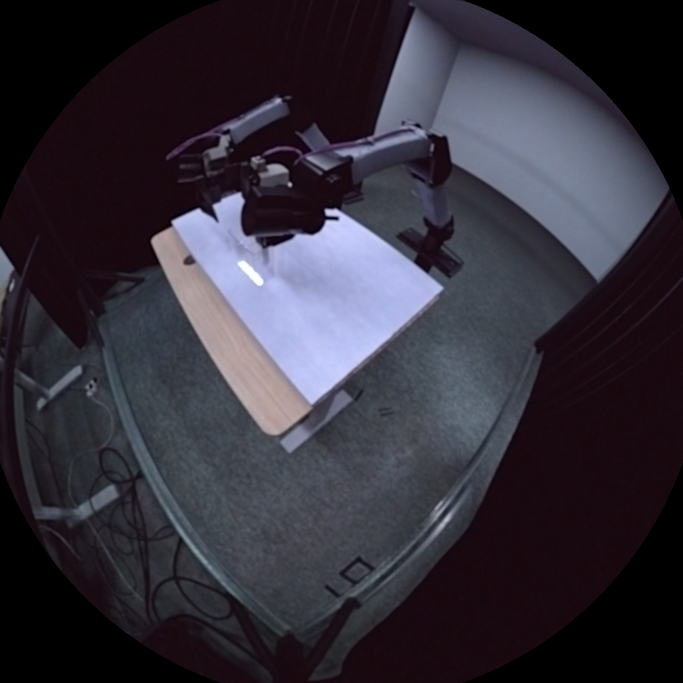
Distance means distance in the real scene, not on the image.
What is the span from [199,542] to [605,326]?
7.120ft

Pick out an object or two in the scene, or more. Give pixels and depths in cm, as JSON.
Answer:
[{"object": "clear plastic divided organizer", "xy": [248, 249], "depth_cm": 51.3}]

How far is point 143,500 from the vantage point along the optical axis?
689 mm

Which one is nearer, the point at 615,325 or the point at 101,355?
the point at 615,325

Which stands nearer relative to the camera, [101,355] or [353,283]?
[353,283]

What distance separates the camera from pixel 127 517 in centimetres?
61.8

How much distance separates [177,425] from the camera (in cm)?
90.3

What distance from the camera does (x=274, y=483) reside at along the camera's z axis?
34.29 inches

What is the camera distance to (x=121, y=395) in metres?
0.871

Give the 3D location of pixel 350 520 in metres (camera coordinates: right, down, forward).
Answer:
(0.037, 0.730, 0.835)

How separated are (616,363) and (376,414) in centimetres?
112.2

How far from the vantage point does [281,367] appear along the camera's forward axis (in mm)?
478

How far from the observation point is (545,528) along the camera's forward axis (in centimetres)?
43.7

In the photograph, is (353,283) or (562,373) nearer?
(353,283)

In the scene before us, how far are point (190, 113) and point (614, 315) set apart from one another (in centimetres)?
251.5

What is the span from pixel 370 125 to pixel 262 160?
1.738 meters

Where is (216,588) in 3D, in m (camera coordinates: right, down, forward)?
(-0.515, 1.014, 0.567)

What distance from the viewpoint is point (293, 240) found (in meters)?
0.675
